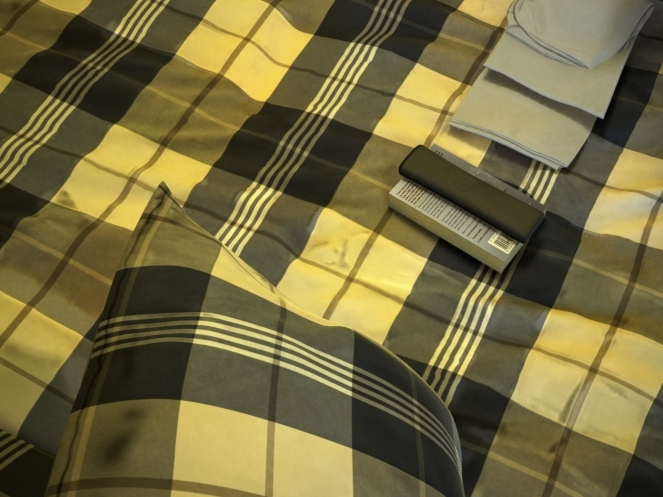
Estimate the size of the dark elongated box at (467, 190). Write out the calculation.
Real span ≈ 18.8 cm
Opposite edges: (406, 156), (535, 229)
Span in pixels = √((535 - 406)² + (229 - 156)²) = 148 px
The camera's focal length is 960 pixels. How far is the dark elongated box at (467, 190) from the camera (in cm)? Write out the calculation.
Distance = focal length × real span / span in pixels = 960 × 18.8 / 148 = 121.9 cm
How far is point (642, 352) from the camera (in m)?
1.12
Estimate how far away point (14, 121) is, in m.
1.26
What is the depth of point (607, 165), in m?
1.29
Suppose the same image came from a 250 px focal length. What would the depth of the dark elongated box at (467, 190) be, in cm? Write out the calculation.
Distance = focal length × real span / span in pixels = 250 × 18.8 / 148 = 31.8 cm
